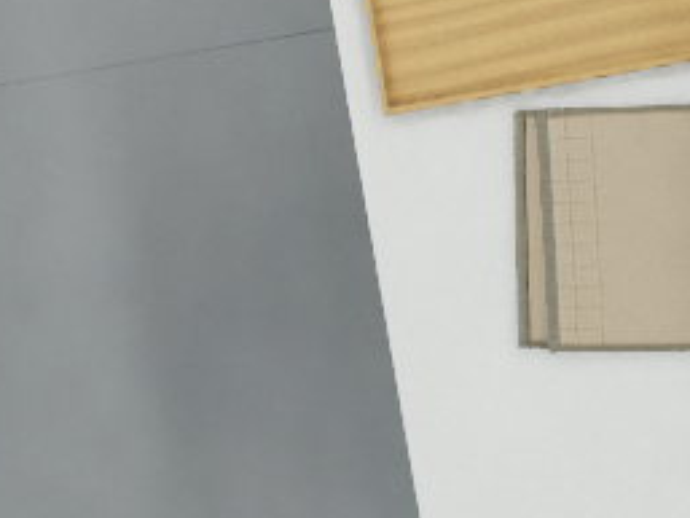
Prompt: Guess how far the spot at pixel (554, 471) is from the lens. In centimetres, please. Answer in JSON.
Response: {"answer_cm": 267}

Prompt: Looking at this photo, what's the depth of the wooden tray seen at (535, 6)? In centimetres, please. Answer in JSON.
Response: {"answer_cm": 269}

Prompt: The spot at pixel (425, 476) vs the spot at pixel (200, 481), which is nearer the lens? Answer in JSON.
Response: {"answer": "spot at pixel (425, 476)"}

